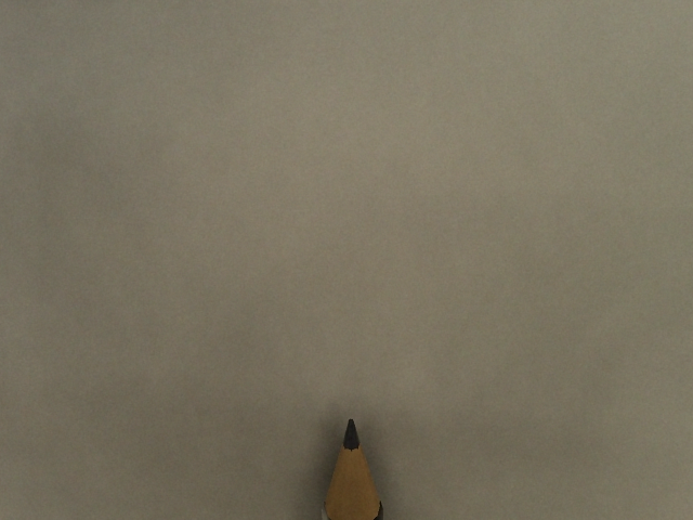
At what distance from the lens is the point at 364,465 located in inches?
3.49

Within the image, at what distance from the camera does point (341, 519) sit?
0.302ft

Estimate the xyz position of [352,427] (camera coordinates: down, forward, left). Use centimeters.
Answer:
(1.9, 8.5, -0.1)

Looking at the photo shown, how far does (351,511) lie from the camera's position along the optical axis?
9.1 cm

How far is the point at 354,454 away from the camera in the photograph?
8.7 centimetres

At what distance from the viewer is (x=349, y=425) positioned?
8.5cm

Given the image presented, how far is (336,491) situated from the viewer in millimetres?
91

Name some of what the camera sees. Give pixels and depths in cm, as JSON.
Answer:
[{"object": "pencil", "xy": [351, 470], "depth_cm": 8.8}]

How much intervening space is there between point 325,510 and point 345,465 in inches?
0.43

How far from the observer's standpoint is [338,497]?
0.298ft

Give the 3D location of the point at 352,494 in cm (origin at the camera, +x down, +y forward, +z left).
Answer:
(2.8, 9.0, -0.1)

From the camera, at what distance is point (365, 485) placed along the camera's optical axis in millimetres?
90
